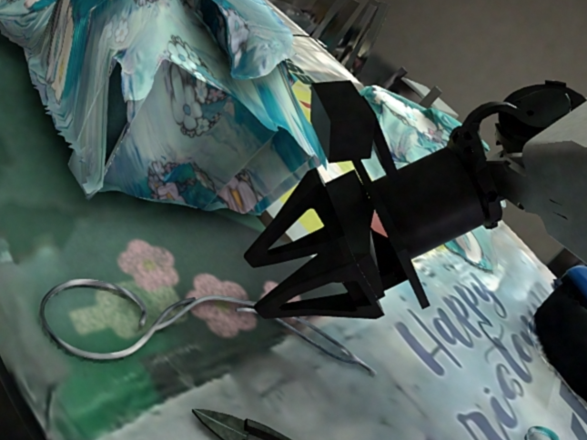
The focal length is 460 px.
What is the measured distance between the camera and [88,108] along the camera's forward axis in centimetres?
30.8

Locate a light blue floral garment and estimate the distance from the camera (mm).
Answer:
[249, 30], 308 mm

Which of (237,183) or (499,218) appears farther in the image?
(237,183)

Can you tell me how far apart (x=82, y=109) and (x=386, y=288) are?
25.4 centimetres

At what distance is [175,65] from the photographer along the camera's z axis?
0.936 feet

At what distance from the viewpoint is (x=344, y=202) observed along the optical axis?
279 mm

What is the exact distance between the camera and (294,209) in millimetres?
300

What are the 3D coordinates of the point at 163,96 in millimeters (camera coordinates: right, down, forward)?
(-90, -83, 299)

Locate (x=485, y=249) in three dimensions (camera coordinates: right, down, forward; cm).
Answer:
(29.0, 4.5, 65.7)

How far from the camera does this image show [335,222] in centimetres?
31.7

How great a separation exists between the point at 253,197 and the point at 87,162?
151 millimetres

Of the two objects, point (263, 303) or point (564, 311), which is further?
point (564, 311)

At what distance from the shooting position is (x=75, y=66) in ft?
1.040

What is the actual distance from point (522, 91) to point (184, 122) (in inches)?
9.15

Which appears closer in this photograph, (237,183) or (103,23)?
(103,23)

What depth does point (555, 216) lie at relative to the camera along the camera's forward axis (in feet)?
0.737

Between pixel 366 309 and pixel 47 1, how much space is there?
0.430 metres

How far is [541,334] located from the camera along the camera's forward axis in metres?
0.553
